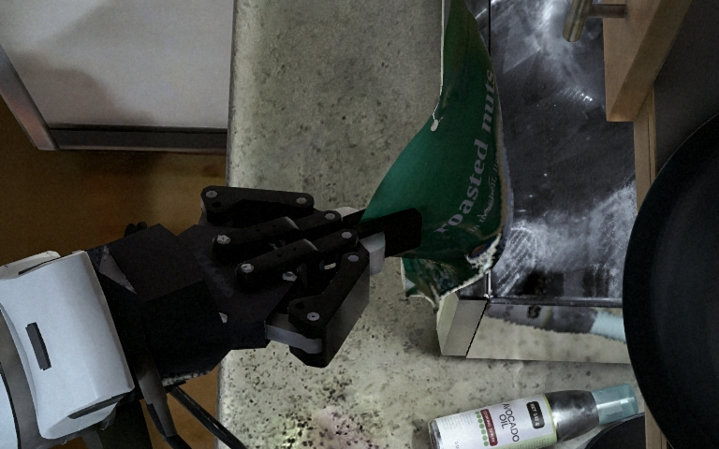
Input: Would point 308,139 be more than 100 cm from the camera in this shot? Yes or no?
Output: yes
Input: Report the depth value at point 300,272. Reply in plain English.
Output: Relative to the camera, point 300,272 sits at a depth of 74 cm.
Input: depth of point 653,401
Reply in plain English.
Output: The distance from the camera to point 653,401 comes out to 89 cm.
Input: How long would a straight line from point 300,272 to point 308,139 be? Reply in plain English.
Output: The vector from point 300,272 to point 308,139 has a length of 90 cm.
